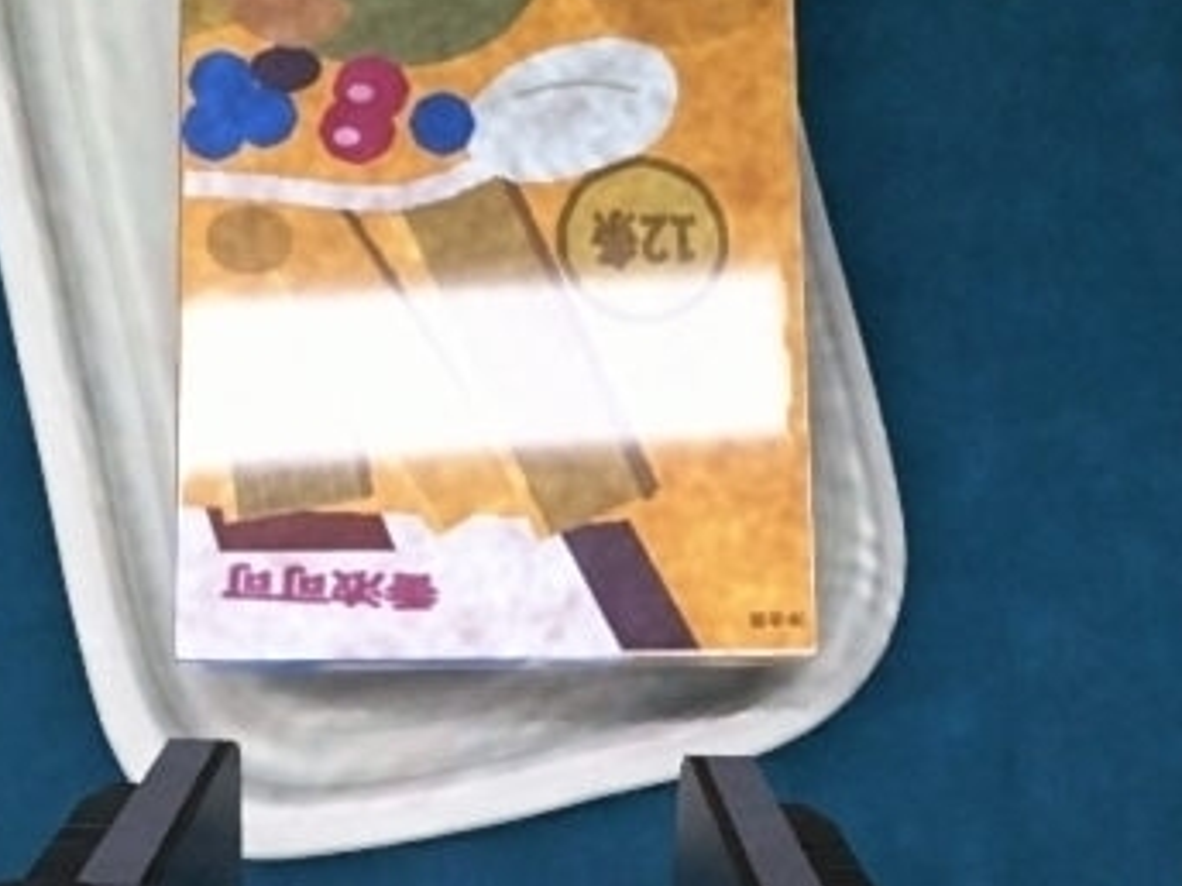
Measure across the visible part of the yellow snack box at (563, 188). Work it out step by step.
Real span ≈ 8.7 cm
Edges: (179, 188), (799, 188)
Apparent span = 799 - 179 = 620 px
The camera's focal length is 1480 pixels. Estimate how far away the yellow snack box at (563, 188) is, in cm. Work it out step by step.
Depth = focal length * real span / apparent span = 1480 * 8.7 / 620 = 20.8 cm
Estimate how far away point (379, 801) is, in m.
0.224
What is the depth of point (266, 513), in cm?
20.1
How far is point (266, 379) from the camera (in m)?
0.203
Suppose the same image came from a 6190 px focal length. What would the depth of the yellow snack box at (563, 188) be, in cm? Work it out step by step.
Depth = focal length * real span / apparent span = 6190 * 8.7 / 620 = 86.9 cm
